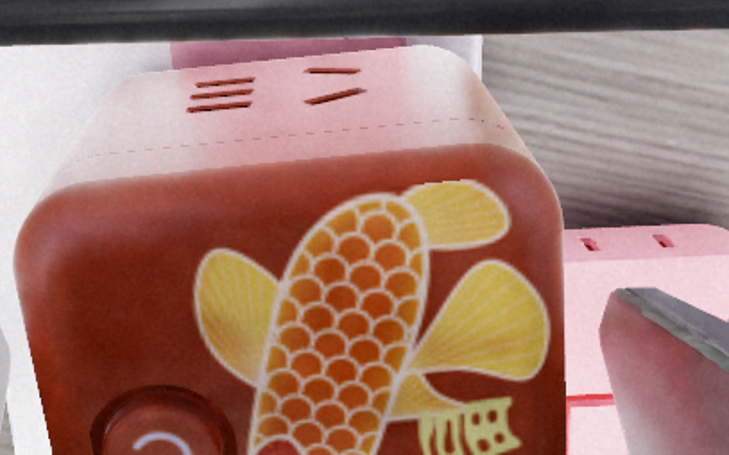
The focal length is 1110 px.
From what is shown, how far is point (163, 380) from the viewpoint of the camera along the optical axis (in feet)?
0.375

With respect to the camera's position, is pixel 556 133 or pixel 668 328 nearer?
pixel 668 328

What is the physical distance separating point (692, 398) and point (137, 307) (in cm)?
6.0

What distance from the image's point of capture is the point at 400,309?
113mm

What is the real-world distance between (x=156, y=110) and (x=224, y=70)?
2.0 centimetres

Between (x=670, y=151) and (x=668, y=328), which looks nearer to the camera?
(x=668, y=328)

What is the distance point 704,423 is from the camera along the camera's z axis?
0.385 feet

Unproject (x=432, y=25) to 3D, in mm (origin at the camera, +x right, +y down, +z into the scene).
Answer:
(3, -8, 43)

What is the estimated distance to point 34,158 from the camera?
165mm

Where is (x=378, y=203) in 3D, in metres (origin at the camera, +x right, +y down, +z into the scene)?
(0.001, -0.002, 0.109)

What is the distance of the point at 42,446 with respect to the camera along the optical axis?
7.19 inches

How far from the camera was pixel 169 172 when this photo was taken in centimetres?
11.2

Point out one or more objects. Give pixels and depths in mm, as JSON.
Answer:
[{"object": "dark red cube adapter", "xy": [398, 246], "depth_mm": 111}]

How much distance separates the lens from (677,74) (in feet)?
0.651

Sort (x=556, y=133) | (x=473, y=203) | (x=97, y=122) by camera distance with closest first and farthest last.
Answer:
(x=473, y=203) < (x=97, y=122) < (x=556, y=133)

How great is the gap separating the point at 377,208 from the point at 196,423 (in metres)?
0.029

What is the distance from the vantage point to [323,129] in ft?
0.401

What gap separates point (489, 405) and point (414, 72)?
0.155 ft
